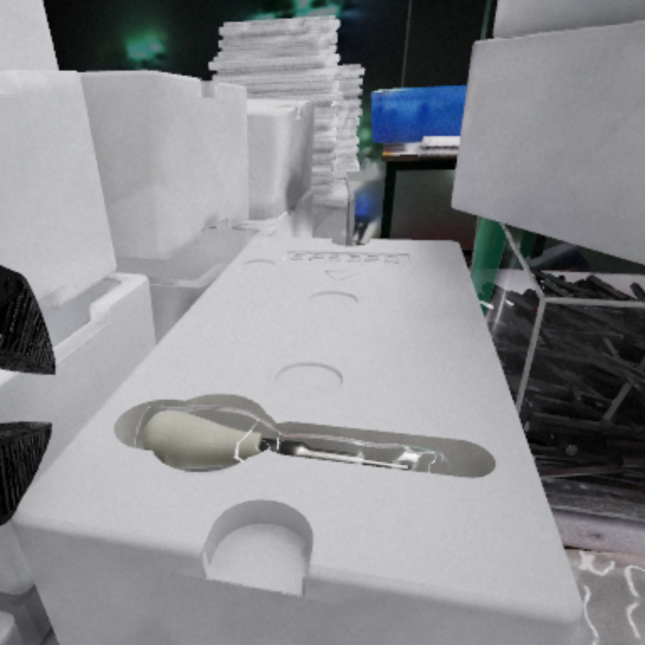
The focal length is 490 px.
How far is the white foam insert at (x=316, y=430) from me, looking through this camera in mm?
187 mm
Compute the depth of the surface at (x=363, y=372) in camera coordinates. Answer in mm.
223 mm
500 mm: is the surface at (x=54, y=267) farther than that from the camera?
no
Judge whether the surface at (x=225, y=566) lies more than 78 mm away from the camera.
yes
